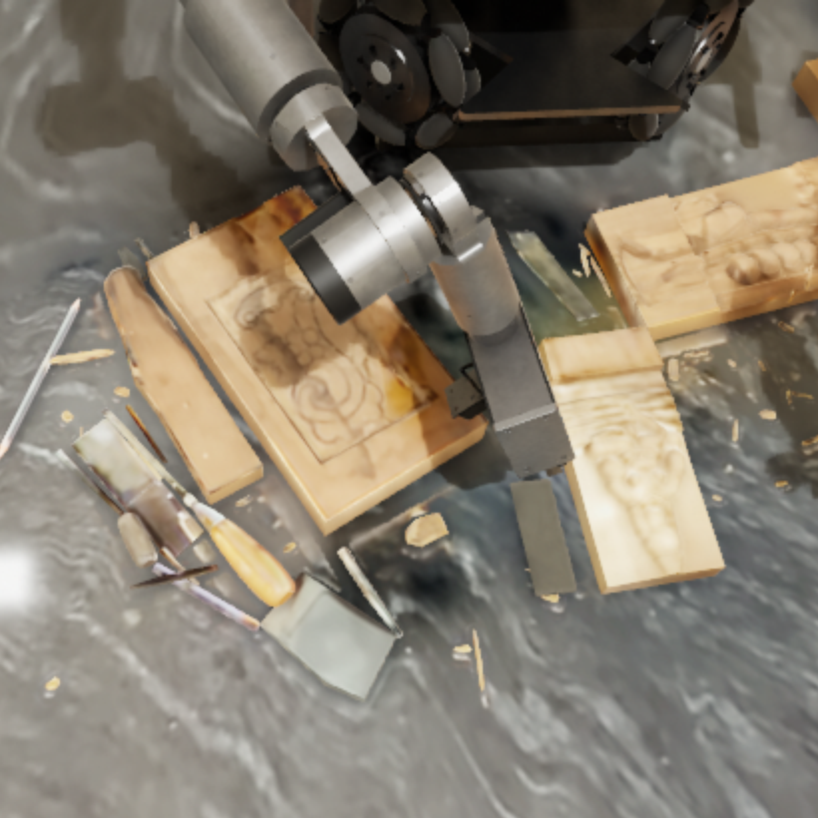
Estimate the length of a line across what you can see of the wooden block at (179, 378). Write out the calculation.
Physical size ≈ 5.6 cm
Endpoints: (146, 399), (199, 366)
Size in the image = √((199 − 146)² + (399 − 366)²) = 62 px
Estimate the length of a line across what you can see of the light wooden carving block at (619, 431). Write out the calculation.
Physical size ≈ 23.4 cm
Endpoints: (591, 333), (663, 584)
Size in the image = √((663 − 591)² + (584 − 333)²) = 261 px
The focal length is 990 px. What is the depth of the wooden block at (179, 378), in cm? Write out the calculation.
Distance from the camera = focal length × physical size ÷ size in the image = 990 × 5.6 ÷ 62 = 89.4 cm
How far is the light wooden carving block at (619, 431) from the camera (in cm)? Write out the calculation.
Distance from the camera = focal length × physical size ÷ size in the image = 990 × 23.4 ÷ 261 = 88.8 cm
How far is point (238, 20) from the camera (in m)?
0.578
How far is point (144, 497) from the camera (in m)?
0.864
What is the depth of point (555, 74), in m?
0.860
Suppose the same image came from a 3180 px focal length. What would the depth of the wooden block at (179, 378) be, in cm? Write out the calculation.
Distance from the camera = focal length × physical size ÷ size in the image = 3180 × 5.6 ÷ 62 = 287.2 cm
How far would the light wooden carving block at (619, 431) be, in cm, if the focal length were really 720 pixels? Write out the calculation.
Distance from the camera = focal length × physical size ÷ size in the image = 720 × 23.4 ÷ 261 = 64.6 cm
